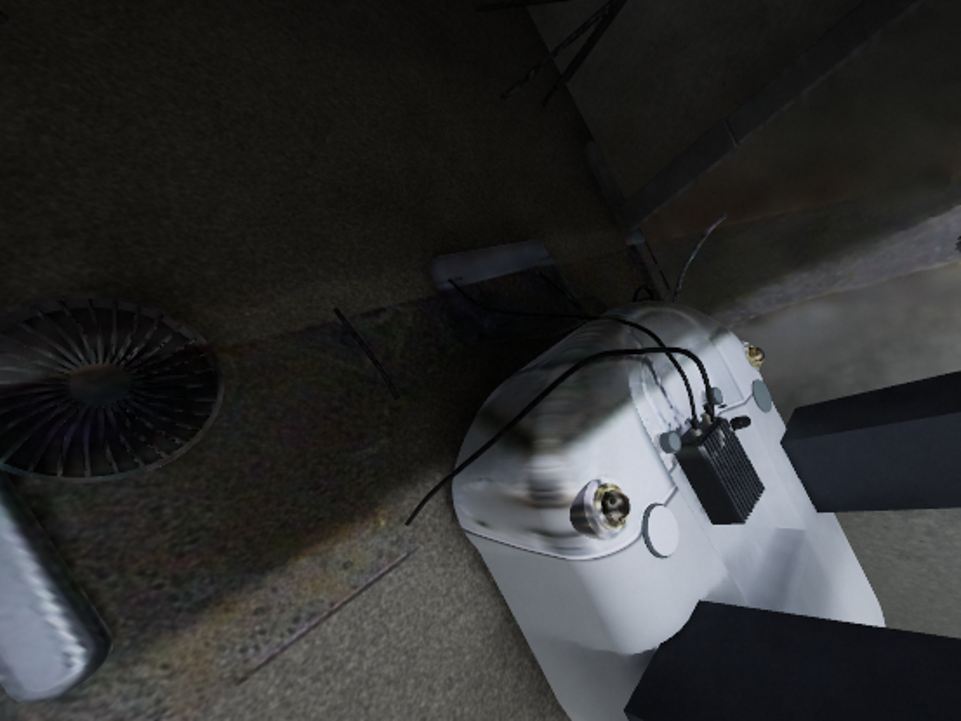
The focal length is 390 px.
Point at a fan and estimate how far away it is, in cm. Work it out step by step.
Position in the image: (110, 423)
Opposite edges: (79, 293), (79, 482)
Size in the image = 482 − 293 = 189 px
Real size ≈ 20.4 cm
Distance = focal length × real size / size in the image = 390 × 20.4 / 189 = 42.1 cm
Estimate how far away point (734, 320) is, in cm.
121.3
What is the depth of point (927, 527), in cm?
106.5
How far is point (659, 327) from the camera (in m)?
0.55
